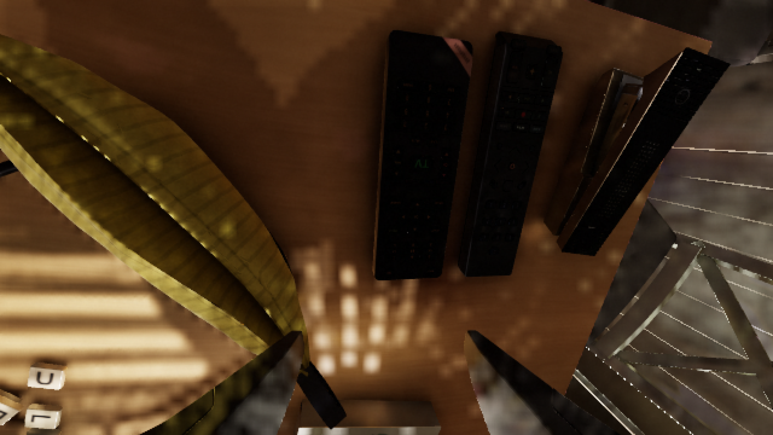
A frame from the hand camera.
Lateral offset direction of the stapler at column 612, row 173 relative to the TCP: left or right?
right
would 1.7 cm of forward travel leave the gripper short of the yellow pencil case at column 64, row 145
yep
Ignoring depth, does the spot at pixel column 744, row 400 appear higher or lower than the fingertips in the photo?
lower
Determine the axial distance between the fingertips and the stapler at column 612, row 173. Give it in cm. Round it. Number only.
11
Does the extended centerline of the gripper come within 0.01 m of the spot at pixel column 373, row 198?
nope
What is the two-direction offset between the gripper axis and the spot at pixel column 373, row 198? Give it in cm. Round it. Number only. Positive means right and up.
(-1, 2)
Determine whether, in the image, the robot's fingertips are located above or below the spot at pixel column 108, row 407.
above
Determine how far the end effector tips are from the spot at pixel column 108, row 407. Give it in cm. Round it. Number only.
26
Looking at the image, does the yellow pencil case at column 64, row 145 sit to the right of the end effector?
nope
